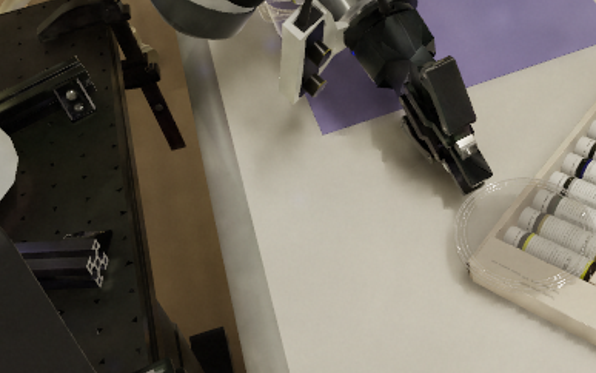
Along the camera's viewing axis, the point at (484, 111) is 80.4 cm out.
From the viewpoint of this photo, the point at (17, 5) is 211.4 cm away.
The direct distance between the point at (484, 111) and the point at (116, 178) works out to 35.9 cm.
Of the point at (314, 236) and the point at (125, 111), nearest the camera position is the point at (314, 236).
The distance between the lens and the point at (313, 250) is 73.2 cm.
